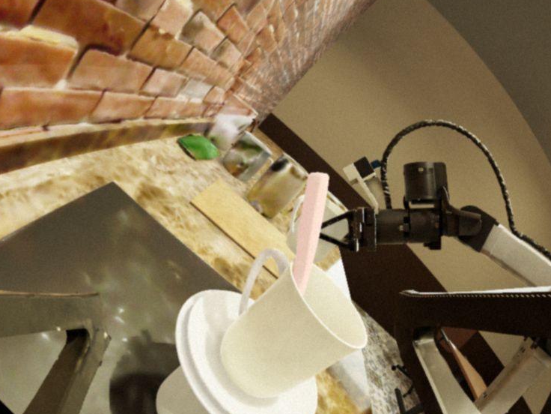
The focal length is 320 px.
### depth check: the shiny cylindrical container located at <255, 151> beyond the white mug located at <281, 331>?
yes

### The spot at <7, 198> — depth? Round it.
It's about 32 cm away.

### Guess how far the spot at <354, 223> is from the lens. Round it.
Approximately 47 cm.

### What's the straight distance from the white mug located at <281, 331> over to the shiny cylindrical container located at <255, 151>? Round it.
Somewhere around 90 cm.

### Which is nearer in depth, the spot at <245, 244> or the spot at <105, 185>?
The spot at <105, 185> is the nearer one.

### closer one? the spot at <2, 252> / the spot at <108, 295>
The closer one is the spot at <2, 252>.

### In this picture, how far from the camera is the spot at <255, 115>? Round it.
Approximately 122 cm.

